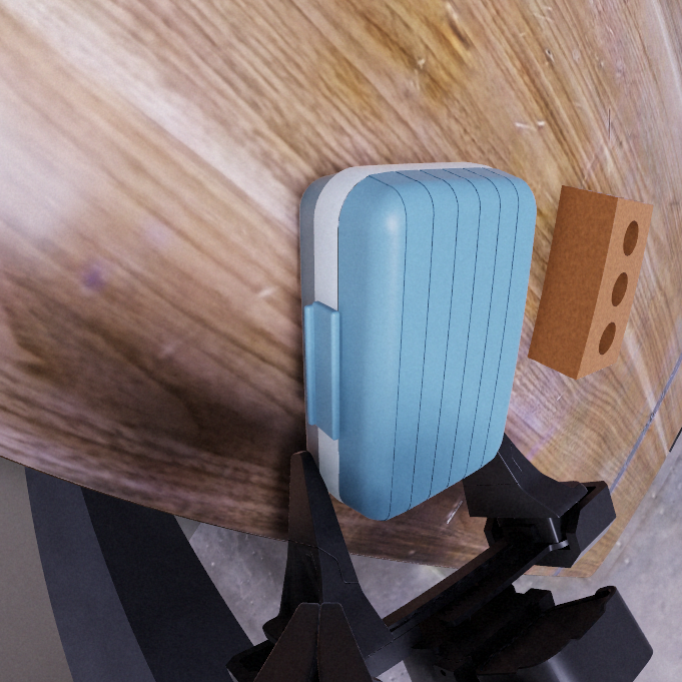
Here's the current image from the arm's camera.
What's the horizontal offset of the light blue hinged box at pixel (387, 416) from the tool tip in this view (m)? Just the number. Use signs: + is left.
=> -0.017
Quick one: fingertip distance to the brown brick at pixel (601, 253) (m)? Just the number.
=> 0.213
wrist view, how much up or down to line the jaws with the light blue hinged box (m)? Just the number. Count up as positive.
=> +0.011
What move in the plane perpendicular to the gripper's axis makes the tool tip face the spot at pixel (648, 107) head-on (m)? Just the number. Positive means left and up.
=> (-0.206, +0.115)
Which way is the spot at pixel (515, 115) from the fingertips, left or right, and how far (m)? Just the number. Count left as positive.
=> -0.079
Vertically, in the tool's frame, how far is it from the tool tip's line to the spot at pixel (515, 115) (m)? Just the number. Positive means up.
=> +0.097
What's the distance between the gripper's fingertips and the spot at pixel (224, 467) (m)? Just the number.
=> 0.092
